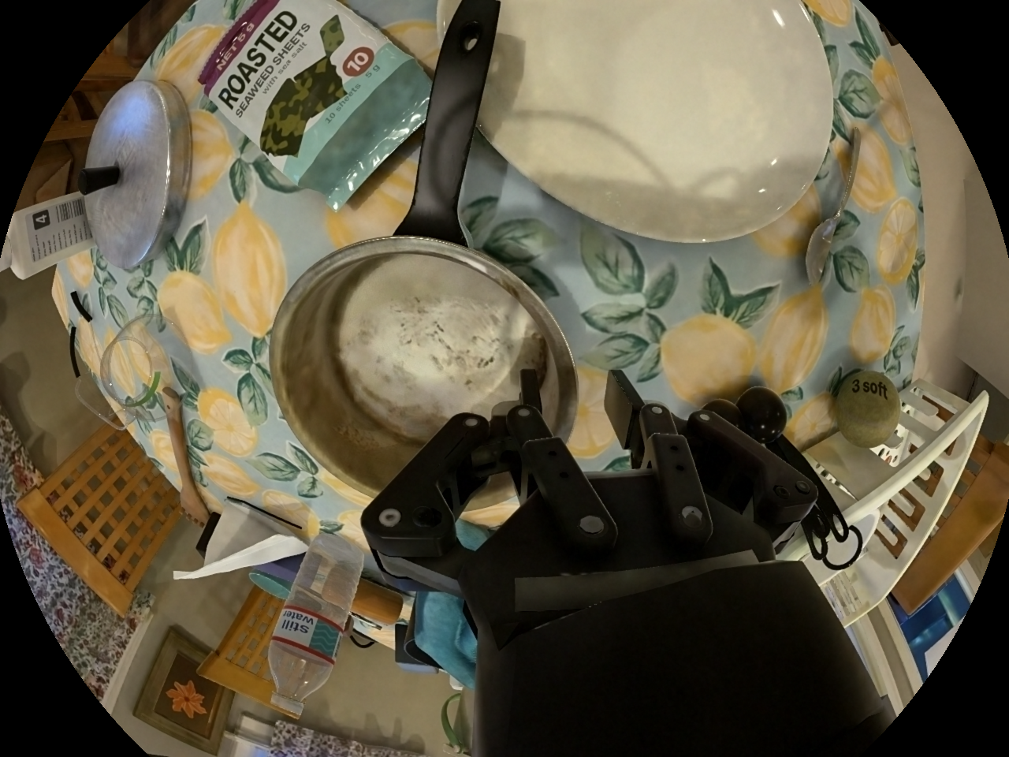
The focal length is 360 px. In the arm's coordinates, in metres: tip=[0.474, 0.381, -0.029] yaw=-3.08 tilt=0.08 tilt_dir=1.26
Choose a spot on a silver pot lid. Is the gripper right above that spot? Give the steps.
Silver pot lid: pixel (143, 198)
Where the gripper would land: (559, 343)
Error right in the image ~ -0.282 m
Error up in the image ~ 0.131 m
Image right, in the arm's axes = (cos(yaw), sin(yaw)) = (cos(-3.08), sin(-3.08)) = (-0.998, -0.062)
Image up, in the arm's axes = (-sin(yaw), cos(yaw)) = (0.062, -0.998)
Move = error right * image right + error up * image up = -0.282 * (-0.998, -0.062) + 0.131 * (0.062, -0.998) = (0.290, -0.113) m
Target = tip + move = (0.474, 0.381) + (0.290, -0.113) = (0.764, 0.268) m
Distance to move = sqrt(0.290**2 + (-0.113)**2) = 0.311 m
Lined up (within 0.02 m)? 0.311 >= 0.02, so no
